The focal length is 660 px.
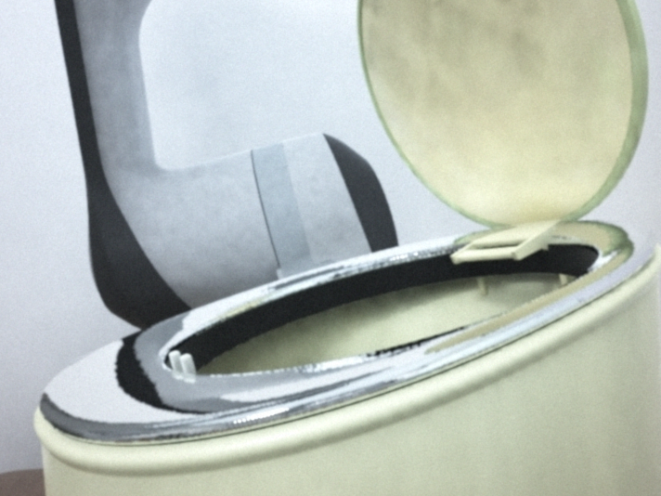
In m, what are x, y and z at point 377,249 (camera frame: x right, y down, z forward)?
(0.027, 0.001, 0.380)

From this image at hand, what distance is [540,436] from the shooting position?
0.091 m

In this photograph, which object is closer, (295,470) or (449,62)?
(295,470)

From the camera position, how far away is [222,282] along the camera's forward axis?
37.7 cm

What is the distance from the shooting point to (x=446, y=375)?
0.280 feet

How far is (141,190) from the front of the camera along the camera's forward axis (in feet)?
1.228

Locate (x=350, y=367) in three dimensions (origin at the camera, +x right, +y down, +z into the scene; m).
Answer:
(0.003, 0.016, 0.090)

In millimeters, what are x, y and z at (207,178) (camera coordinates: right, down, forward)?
(-71, -40, 382)

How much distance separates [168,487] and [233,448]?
0.012 metres

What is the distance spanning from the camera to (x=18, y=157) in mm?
583

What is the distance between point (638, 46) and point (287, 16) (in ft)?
1.717

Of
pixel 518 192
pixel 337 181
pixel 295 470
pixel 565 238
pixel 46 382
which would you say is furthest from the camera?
pixel 46 382

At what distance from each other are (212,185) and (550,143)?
249 millimetres

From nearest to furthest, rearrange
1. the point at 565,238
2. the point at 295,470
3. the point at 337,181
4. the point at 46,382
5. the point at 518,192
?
the point at 295,470
the point at 565,238
the point at 518,192
the point at 337,181
the point at 46,382

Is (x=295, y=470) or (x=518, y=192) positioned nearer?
(x=295, y=470)

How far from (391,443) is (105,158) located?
325 millimetres

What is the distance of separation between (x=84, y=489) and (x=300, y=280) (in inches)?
4.19

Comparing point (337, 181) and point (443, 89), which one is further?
point (337, 181)

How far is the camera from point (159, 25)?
60.1 cm

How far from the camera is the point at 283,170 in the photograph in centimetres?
37.6

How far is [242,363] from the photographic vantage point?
194 millimetres

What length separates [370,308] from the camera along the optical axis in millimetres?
205

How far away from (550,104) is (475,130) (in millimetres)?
27
